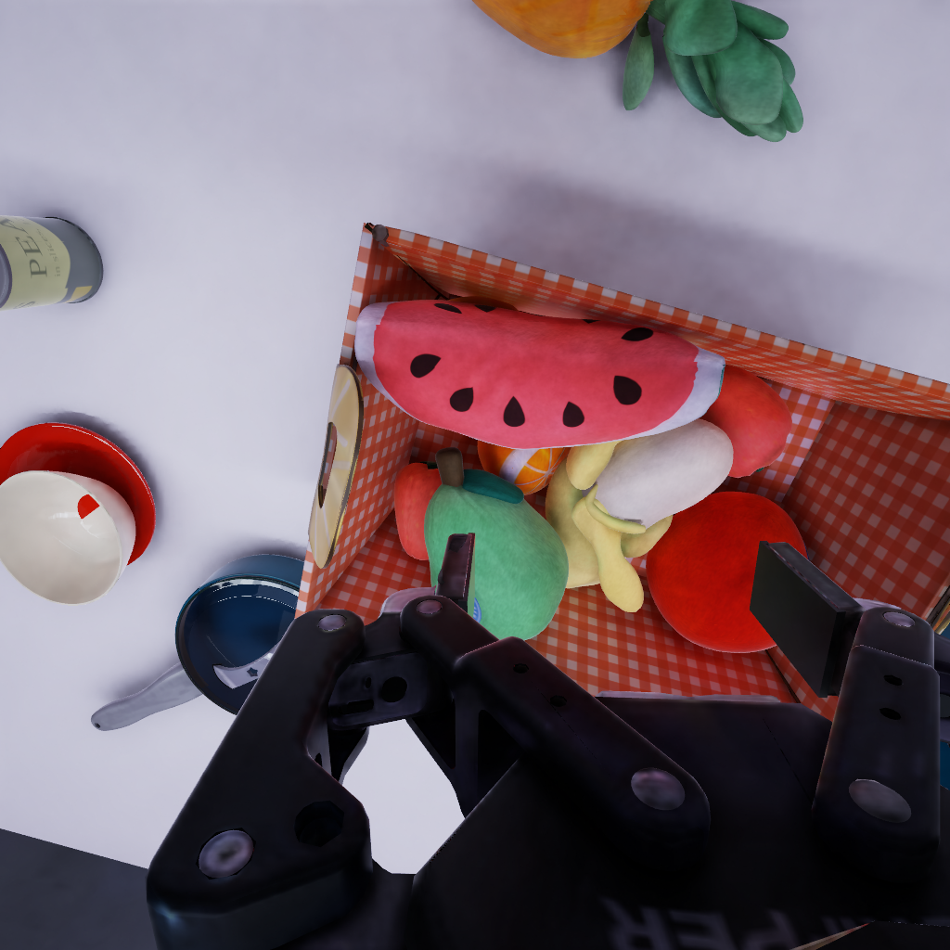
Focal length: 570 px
Prompt: How wide is the watermelon plush toy at pixel (542,384), for grasping purposes? Answer in a sentence.
Response: The span of the watermelon plush toy at pixel (542,384) from edge to edge is 2.1 in.

Prompt: The watermelon plush toy at pixel (542,384), length end to end? Answer in a sentence.
Response: Lengthwise, the watermelon plush toy at pixel (542,384) comes in at around 5.1 in.

Prompt: Which of the cream bowl at pixel (33,558) and the watermelon plush toy at pixel (542,384) is at the front, depth-wise? Answer in a sentence.
Response: Between the cream bowl at pixel (33,558) and the watermelon plush toy at pixel (542,384), the lens is nearest to the watermelon plush toy.

Prompt: what is distance of the small teal pan at pixel (161,691) to the camera
Answer in a sentence.
Response: The distance from the camera to the small teal pan at pixel (161,691) is 14.9 in.

